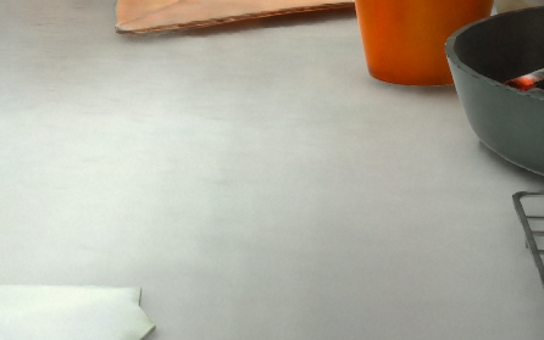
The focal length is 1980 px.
[INFO] true distance the spot at column 508, row 152 to the spot at column 384, row 241 (cm): 10.6
[INFO] the spot at column 164, row 227 distance from viewpoint (cm): 70.9
[INFO] viewer distance to the spot at column 384, row 241 (cm): 69.3
[INFO] the spot at column 534, row 105 camera distance (cm): 74.6
[INFO] true distance the spot at column 78, row 183 to the spot at column 44, row 189 (cm): 1.5
[INFO] straight-line distance the spot at column 164, row 227 to the spot at column 534, row 105 (cm): 14.9
